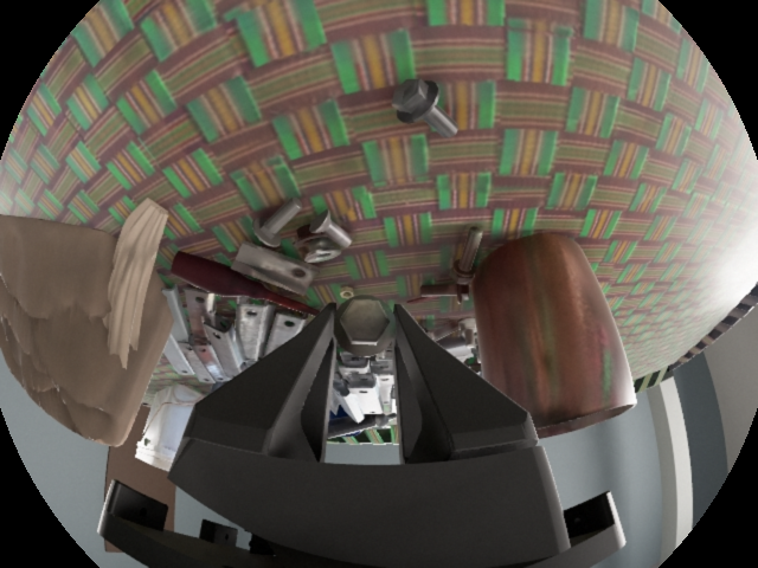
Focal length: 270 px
Prompt: Is the grey hex bolt at (x=373, y=334)'s width under 10 millimeters?
Response: Nope

Prompt: I want the one farther from the camera, the grey hex bolt at (x=373, y=334) or the round copper-coloured container at (x=527, y=303).
Response: round copper-coloured container

Prompt: distance the grey hex bolt at (x=373, y=334) and the grey bolt at (x=342, y=238)
Use millimetres. Digits only.
Response: 104

